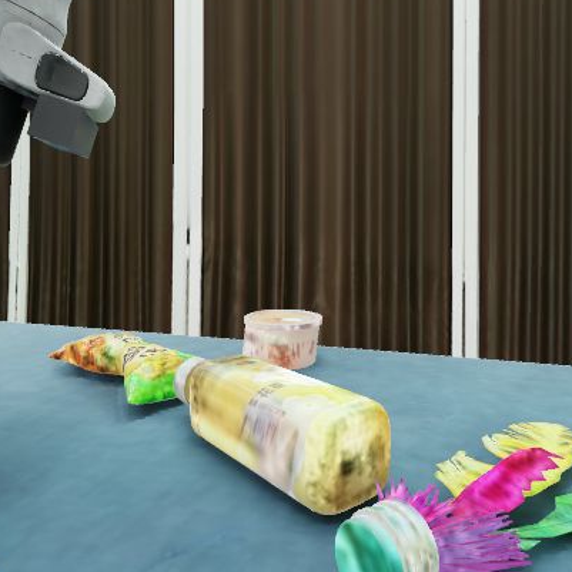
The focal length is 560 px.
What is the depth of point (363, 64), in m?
1.114
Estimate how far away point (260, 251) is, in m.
1.134
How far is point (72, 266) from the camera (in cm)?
132.8
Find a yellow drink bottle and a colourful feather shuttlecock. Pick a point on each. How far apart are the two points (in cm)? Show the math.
Yellow drink bottle: at (295, 434), depth ≈ 31.5 cm
Colourful feather shuttlecock: at (377, 561), depth ≈ 23.4 cm
Gap in the image plane ≈ 3.8 cm
Depth gap = 31.5 - 23.4 = 8.1 cm
Straight-line distance = √(gap in the image plane² + depth gap²) = √(3.8² + 8.1²) = 8.9 cm
